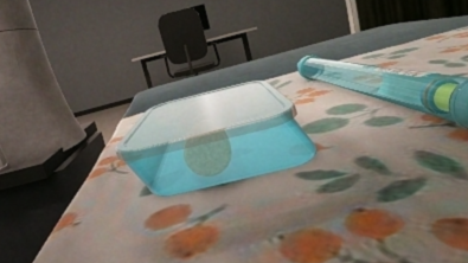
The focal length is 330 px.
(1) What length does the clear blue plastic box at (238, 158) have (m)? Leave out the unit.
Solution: 0.105
